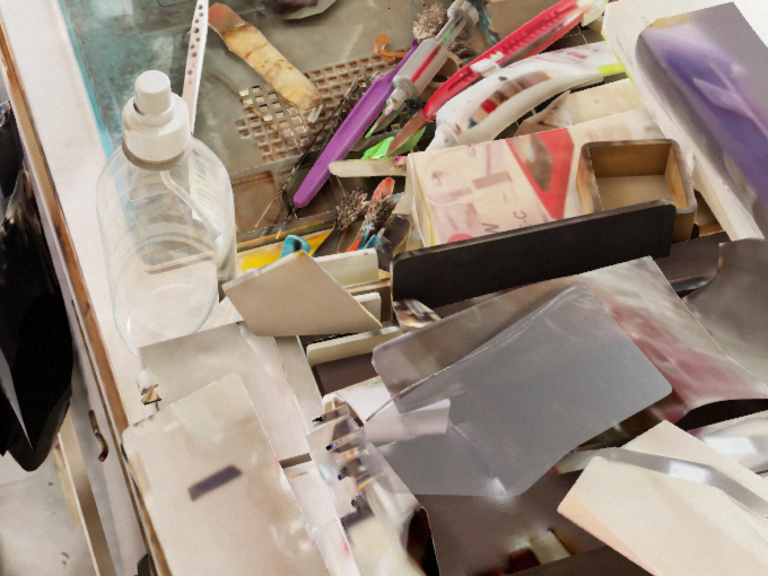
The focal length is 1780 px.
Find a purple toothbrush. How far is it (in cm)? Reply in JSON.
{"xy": [384, 84], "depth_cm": 104.7}
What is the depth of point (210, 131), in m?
1.041
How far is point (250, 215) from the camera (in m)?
1.007
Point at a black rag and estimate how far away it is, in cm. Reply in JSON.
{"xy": [29, 350], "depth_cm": 119.1}
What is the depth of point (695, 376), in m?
0.841
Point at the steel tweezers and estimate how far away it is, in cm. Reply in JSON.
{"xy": [195, 43], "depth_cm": 105.3}
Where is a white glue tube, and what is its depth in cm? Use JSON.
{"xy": [504, 90], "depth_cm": 100.7}
